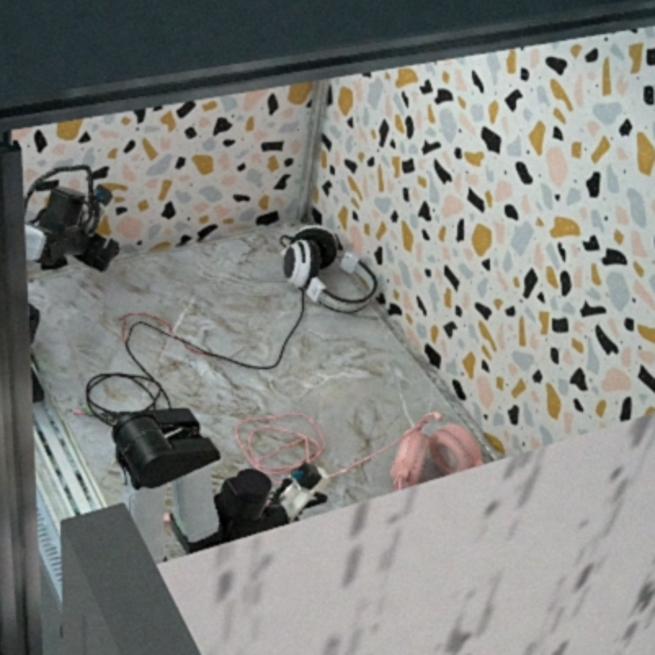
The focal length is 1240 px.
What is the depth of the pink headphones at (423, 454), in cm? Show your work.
Actual size ~ 15.3 cm
Endpoints: (393, 464), (475, 439)
Apparent size = sqrt((475 - 393)**2 + (464 - 439)**2) = 86 px
Depth = focal length * actual size / apparent size = 1240 * 15.3 / 86 = 220.6 cm
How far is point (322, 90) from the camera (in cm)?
258.2
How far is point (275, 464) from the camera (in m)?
2.23
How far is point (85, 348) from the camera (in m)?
2.41
